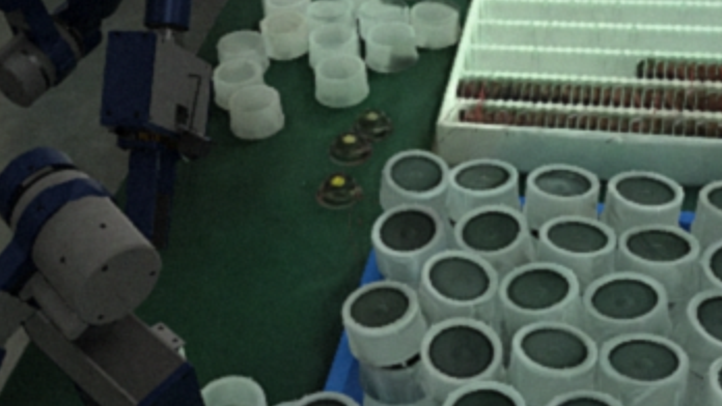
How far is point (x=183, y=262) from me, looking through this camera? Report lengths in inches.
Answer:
45.8 inches
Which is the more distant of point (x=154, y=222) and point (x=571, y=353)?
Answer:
point (x=154, y=222)
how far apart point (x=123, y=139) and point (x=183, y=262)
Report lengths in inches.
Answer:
9.5 inches
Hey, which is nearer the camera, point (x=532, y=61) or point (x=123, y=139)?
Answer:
point (x=123, y=139)
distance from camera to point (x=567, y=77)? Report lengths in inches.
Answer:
50.4 inches
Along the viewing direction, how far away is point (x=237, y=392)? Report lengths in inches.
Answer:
39.1 inches
